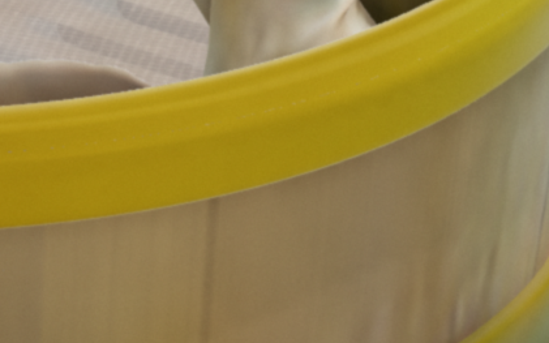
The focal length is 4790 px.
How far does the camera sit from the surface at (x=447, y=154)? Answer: Approximately 26.2 inches.
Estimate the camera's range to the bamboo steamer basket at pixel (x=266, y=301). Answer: Approximately 25.6 inches.
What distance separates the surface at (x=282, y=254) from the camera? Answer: Approximately 25.5 inches.
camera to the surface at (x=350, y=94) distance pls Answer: Approximately 25.3 inches.
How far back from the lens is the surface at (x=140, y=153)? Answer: Approximately 24.6 inches.
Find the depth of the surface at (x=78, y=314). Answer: Approximately 24.9 inches.
